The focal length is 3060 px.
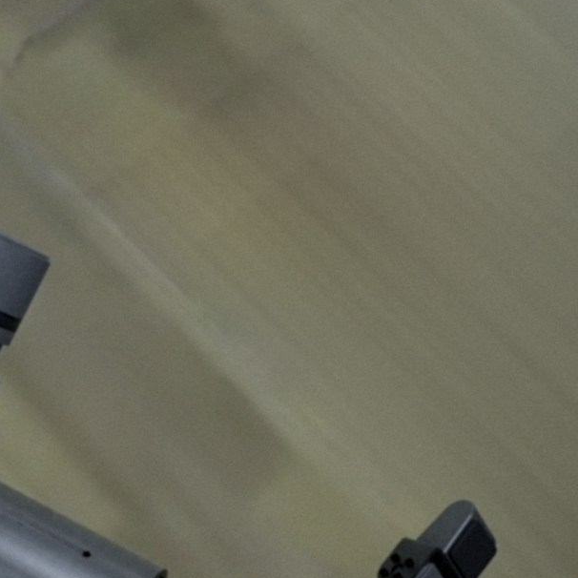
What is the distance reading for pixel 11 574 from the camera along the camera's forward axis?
1.17 m

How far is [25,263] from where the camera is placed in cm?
118.9

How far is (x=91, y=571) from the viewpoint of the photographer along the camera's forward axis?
1.17 m

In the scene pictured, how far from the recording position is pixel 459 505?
4.267 feet

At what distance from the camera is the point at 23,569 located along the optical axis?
46.01 inches

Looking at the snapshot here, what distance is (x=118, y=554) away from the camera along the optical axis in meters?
1.18
